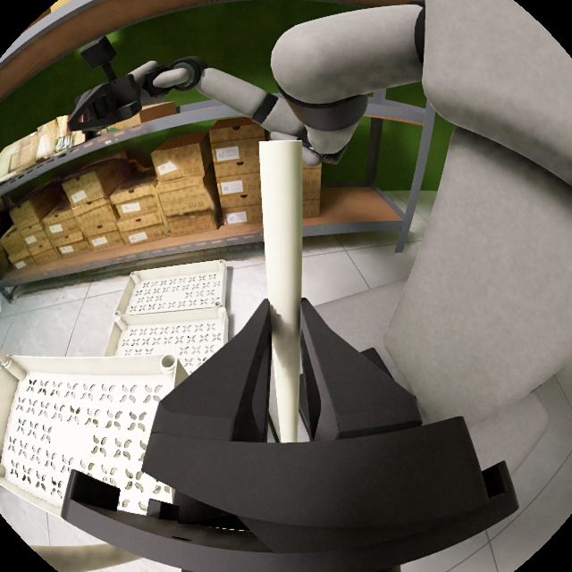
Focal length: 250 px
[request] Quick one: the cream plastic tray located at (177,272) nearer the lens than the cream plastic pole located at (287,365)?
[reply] No.
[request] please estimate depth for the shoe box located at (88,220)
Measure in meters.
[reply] It's about 0.670 meters away.
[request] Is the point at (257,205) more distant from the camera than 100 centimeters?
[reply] No.
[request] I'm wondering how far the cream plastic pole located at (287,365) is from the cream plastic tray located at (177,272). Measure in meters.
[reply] I get 0.759 meters.
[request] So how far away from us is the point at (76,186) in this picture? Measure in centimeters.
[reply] Its depth is about 57.4 centimeters.
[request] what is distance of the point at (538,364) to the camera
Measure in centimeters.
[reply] That's 10.1 centimeters.
